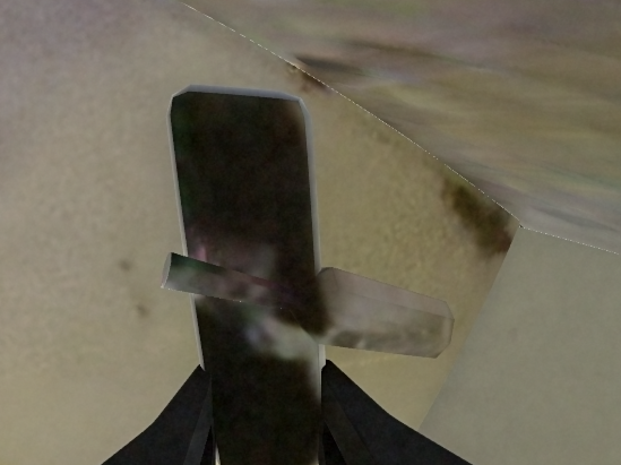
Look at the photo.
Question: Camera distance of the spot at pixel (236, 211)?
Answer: From the lens, the spot at pixel (236, 211) is about 9.4 cm away.

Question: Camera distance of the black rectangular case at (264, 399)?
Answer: From the lens, the black rectangular case at (264, 399) is about 10.3 cm away.

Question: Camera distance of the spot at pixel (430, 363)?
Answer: From the lens, the spot at pixel (430, 363) is about 16.2 cm away.

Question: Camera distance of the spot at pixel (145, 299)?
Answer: From the lens, the spot at pixel (145, 299) is about 12.5 cm away.

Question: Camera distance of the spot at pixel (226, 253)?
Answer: From the lens, the spot at pixel (226, 253) is about 9.5 cm away.

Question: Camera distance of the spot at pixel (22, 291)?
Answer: From the lens, the spot at pixel (22, 291) is about 11.3 cm away.

